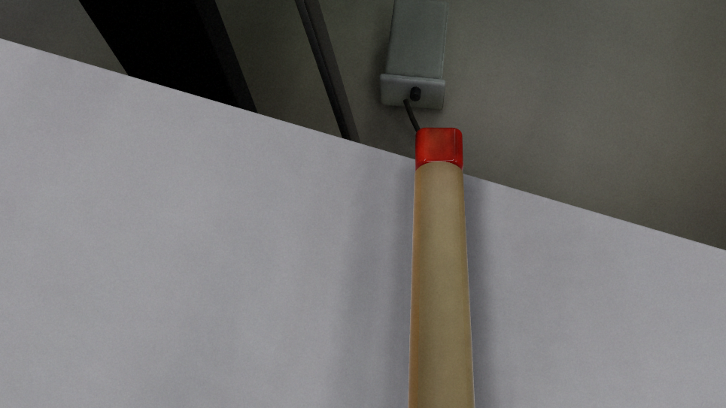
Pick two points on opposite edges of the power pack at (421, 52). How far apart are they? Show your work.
Physical size ≈ 9.7 cm
Edges: (387, 50), (444, 55)
Size in pixels = √((444 − 387)² + (55 − 50)²) = 57 px
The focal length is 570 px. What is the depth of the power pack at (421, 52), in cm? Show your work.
Distance from the camera = focal length × physical size ÷ size in pixels = 570 × 9.7 ÷ 57 = 97.0 cm
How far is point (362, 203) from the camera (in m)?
0.144
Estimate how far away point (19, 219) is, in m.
0.141
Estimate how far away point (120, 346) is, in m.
0.131
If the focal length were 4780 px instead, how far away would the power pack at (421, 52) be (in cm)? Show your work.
Distance from the camera = focal length × physical size ÷ size in pixels = 4780 × 9.7 ÷ 57 = 813.4 cm
